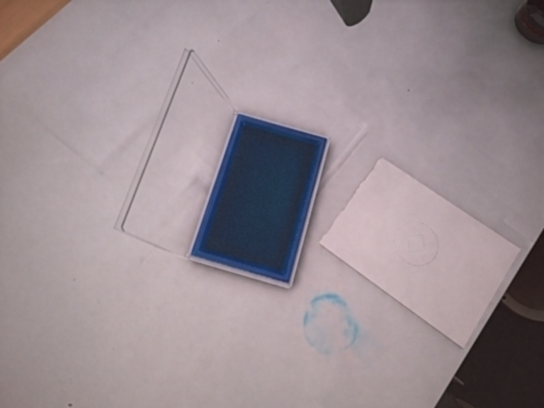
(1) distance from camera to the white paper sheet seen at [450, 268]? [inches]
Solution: Approximately 13.7 in
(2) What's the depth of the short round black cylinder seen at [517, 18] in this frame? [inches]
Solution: Approximately 16.3 in
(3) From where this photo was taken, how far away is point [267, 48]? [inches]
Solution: Approximately 15.6 in
